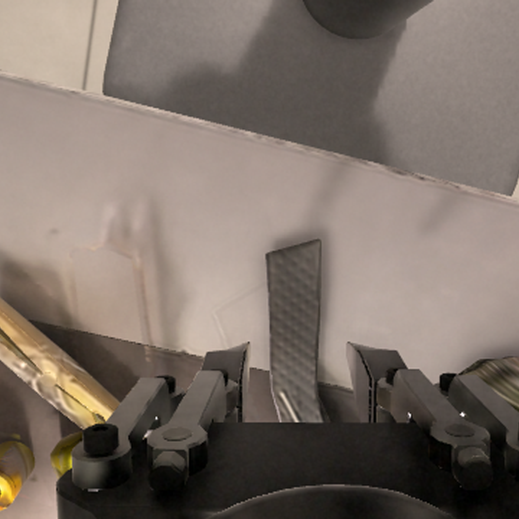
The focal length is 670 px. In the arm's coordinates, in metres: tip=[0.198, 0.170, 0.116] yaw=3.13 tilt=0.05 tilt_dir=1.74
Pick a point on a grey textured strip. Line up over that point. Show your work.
Grey textured strip: at (289, 264)
Going straight down, the gripper lands at: (296, 332)
Error right in the picture ~ -0.002 m
Error up in the picture ~ 0.027 m
Picture right, in the arm's axes = (cos(yaw), sin(yaw)) = (cos(3.13), sin(3.13)) = (-1.000, 0.012)
Picture up, in the arm's axes = (-sin(yaw), cos(yaw)) = (-0.012, -1.000)
Move = error right * picture right + error up * picture up = -0.002 * (-1.000, 0.012) + 0.027 * (-0.012, -1.000) = (0.002, -0.027) m
Target = tip + move = (0.198, 0.170) + (0.002, -0.027) = (0.200, 0.143) m
Distance to move = sqrt(0.002**2 + (-0.027)**2) = 0.027 m
Lined up before moving (within 0.02 m)? 0.027 >= 0.02, so no
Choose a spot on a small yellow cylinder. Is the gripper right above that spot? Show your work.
Small yellow cylinder: at (7, 463)
Going straight down, the gripper lands at: (296, 332)
Error right in the picture ~ -0.105 m
Error up in the picture ~ -0.044 m
Picture right, in the arm's axes = (cos(yaw), sin(yaw)) = (cos(3.13), sin(3.13)) = (-1.000, 0.012)
Picture up, in the arm's axes = (-sin(yaw), cos(yaw)) = (-0.012, -1.000)
Move = error right * picture right + error up * picture up = -0.105 * (-1.000, 0.012) + (-0.044) * (-0.012, -1.000) = (0.106, 0.043) m
Target = tip + move = (0.198, 0.170) + (0.106, 0.043) = (0.304, 0.213) m
Distance to move = sqrt(0.106**2 + 0.043**2) = 0.114 m
Lined up (within 0.02 m)? 0.114 >= 0.02, so no
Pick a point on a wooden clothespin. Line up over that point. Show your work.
Wooden clothespin: at (46, 362)
Going straight down, the gripper lands at: (296, 332)
Error right in the picture ~ -0.090 m
Error up in the picture ~ -0.007 m
Picture right, in the arm's axes = (cos(yaw), sin(yaw)) = (cos(3.13), sin(3.13)) = (-1.000, 0.012)
Picture up, in the arm's axes = (-sin(yaw), cos(yaw)) = (-0.012, -1.000)
Move = error right * picture right + error up * picture up = -0.090 * (-1.000, 0.012) + (-0.007) * (-0.012, -1.000) = (0.090, 0.006) m
Target = tip + move = (0.198, 0.170) + (0.090, 0.006) = (0.288, 0.176) m
Distance to move = sqrt(0.090**2 + 0.006**2) = 0.090 m
Lined up before moving (within 0.02 m)? 0.090 >= 0.02, so no
